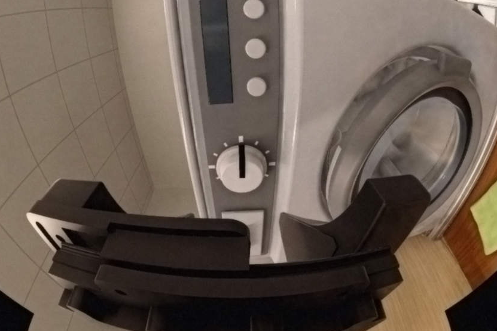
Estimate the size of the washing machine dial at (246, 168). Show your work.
Physical span ≈ 4.8 cm
Edge pixels: (216, 168), (266, 168)
Span in pixels = 266 - 216 = 50 px
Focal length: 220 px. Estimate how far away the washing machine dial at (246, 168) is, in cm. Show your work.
Distance from the camera = focal length * physical span / span in pixels = 220 * 4.8 / 50 = 21.1 cm
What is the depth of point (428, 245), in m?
0.29
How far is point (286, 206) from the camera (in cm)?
23.1
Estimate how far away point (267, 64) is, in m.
0.17
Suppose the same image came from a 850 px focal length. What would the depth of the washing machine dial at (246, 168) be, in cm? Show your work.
Distance from the camera = focal length * physical span / span in pixels = 850 * 4.8 / 50 = 81.6 cm
